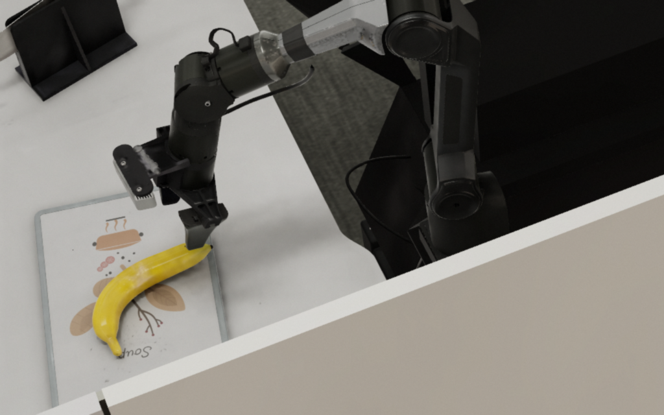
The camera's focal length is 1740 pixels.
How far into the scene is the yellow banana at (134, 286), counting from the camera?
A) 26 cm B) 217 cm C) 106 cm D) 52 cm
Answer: B)
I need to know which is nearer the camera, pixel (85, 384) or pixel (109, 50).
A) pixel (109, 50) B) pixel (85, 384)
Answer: B)
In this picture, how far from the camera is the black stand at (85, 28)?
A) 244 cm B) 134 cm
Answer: A)
